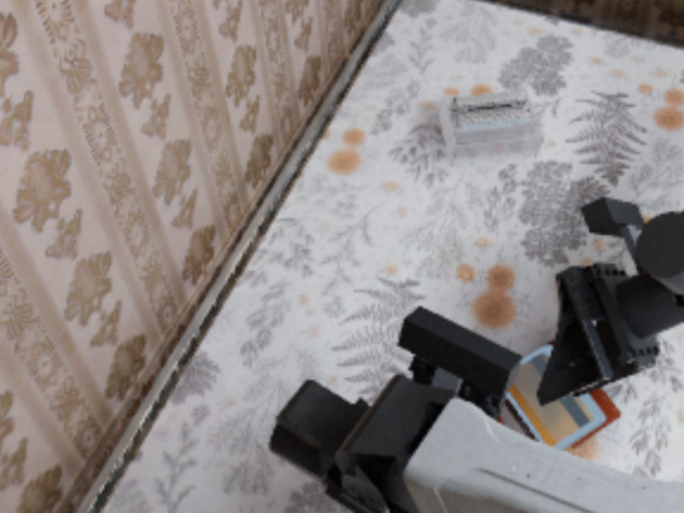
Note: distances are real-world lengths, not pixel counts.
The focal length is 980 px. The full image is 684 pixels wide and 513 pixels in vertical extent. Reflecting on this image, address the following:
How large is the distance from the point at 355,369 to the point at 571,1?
0.652 meters

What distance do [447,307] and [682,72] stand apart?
18.86 inches

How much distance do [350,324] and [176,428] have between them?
0.192 meters

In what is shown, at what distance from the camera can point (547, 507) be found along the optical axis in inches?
22.61

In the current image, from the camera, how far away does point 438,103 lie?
47.84 inches

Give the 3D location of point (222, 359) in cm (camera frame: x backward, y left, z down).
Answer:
(-102.5, 11.5, 10.0)

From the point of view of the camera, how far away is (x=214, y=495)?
944 millimetres

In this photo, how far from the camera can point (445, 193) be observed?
113.0 centimetres

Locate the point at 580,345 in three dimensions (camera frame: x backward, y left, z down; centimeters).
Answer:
(-86.5, -21.2, 8.0)

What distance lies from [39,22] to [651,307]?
541 mm

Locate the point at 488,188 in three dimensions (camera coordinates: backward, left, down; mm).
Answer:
(-1130, -170, -78)

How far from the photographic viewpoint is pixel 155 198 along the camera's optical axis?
95.3 cm

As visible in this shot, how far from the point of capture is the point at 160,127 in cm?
91.9

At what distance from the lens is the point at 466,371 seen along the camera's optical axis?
733 millimetres

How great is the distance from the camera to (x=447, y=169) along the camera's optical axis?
1.150 m

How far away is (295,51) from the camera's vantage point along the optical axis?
1.154 metres
